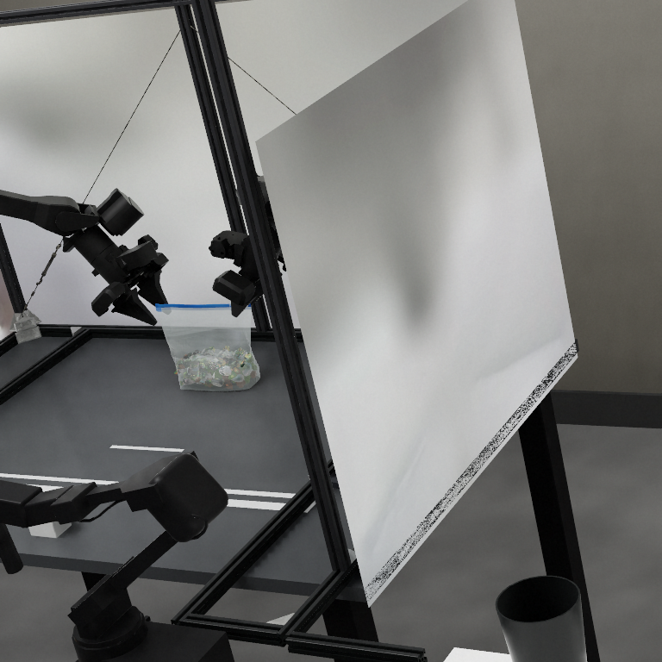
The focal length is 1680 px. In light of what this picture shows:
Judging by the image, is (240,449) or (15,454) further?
(15,454)

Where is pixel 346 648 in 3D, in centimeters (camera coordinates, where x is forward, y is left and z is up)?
(207.9, -2.0, -39.3)

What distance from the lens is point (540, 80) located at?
150.68 inches

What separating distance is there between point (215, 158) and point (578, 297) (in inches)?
52.41

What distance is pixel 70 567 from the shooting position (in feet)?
8.233

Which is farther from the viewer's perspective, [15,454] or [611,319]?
[611,319]

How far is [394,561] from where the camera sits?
7.570 feet

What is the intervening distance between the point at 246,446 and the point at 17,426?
0.510m

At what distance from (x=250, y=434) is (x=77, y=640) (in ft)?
2.322

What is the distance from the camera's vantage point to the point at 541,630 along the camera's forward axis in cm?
176.5

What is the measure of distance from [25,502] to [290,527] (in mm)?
478

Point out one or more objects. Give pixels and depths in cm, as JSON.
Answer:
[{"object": "dark tumbler", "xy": [544, 602], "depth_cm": 185.1}, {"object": "clear resealable bag", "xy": [194, 344], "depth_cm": 294.2}]

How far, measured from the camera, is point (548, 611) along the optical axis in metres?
1.854

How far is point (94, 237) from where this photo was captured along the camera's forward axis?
9.693ft

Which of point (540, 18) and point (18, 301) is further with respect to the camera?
point (540, 18)

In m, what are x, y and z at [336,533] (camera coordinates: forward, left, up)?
(2.229, -0.007, -0.269)

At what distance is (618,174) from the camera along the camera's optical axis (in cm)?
383.4

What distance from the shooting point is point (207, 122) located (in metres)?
2.964
